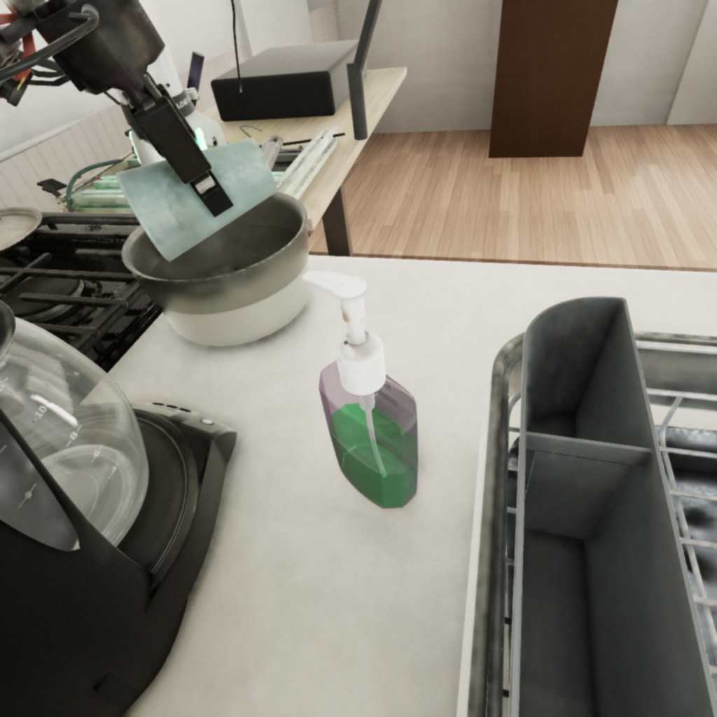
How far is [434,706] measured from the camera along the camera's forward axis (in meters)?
0.24

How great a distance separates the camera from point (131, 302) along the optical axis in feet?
1.70

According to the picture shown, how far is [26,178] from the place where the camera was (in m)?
1.19

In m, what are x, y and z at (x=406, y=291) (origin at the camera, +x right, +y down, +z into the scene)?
(0.056, -0.078, 0.513)

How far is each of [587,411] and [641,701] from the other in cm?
15.1

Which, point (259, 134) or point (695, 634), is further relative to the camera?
point (259, 134)

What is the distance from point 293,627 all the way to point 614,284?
0.45m

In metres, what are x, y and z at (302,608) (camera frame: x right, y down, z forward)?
(-0.036, 0.160, 0.281)

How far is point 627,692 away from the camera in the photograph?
0.522ft

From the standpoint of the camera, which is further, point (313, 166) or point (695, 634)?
point (313, 166)

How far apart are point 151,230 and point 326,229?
1584mm

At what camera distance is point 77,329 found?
0.47 metres

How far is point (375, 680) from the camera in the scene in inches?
9.81

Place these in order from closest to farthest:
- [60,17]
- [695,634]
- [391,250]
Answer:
[695,634] → [60,17] → [391,250]

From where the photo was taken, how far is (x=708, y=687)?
0.12 m

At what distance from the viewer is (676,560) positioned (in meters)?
0.14

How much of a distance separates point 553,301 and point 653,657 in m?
0.38
